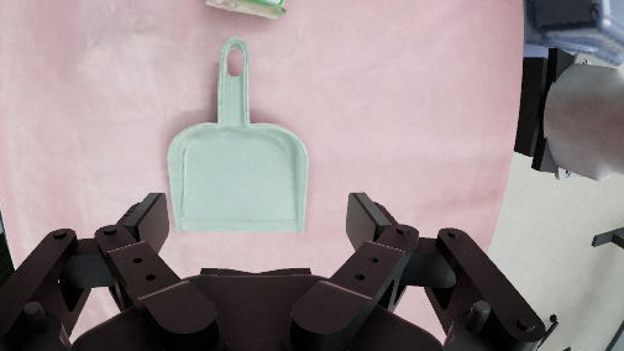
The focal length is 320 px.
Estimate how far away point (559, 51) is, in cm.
28.9
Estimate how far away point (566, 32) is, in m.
0.363
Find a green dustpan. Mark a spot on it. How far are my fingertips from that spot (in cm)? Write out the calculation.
Where the fingertips would meet: pixel (257, 207), depth ≈ 15.1 cm
Green dustpan: pixel (215, 163), depth ≈ 32.8 cm
Ahead = object depth − fingertip depth = 32.8 − 15.1 = 17.7 cm
Right of the fingertips ≈ -5.2 cm
Down from the fingertips ≈ -1.2 cm
Total distance = √(ahead² + right² + down²) = √(17.7² + (-5.2)² + (-1.2)²) = 18.5 cm
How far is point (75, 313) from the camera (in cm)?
8.1
